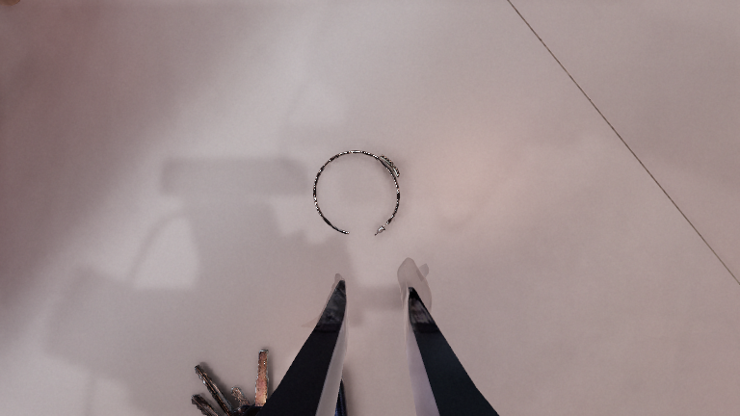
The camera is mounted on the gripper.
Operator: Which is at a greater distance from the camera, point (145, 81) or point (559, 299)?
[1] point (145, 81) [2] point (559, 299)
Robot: [2] point (559, 299)
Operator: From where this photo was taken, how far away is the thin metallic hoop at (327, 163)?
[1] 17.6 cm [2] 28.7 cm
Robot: [1] 17.6 cm
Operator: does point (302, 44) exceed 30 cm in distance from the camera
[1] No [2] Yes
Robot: [1] No
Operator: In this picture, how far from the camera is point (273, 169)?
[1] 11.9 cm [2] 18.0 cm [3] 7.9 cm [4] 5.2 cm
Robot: [2] 18.0 cm
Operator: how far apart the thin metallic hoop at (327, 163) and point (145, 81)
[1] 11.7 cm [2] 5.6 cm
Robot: [1] 11.7 cm
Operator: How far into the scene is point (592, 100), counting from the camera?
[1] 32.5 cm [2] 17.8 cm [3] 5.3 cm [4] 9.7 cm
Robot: [2] 17.8 cm
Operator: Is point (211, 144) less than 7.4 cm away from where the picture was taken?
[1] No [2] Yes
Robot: [1] No
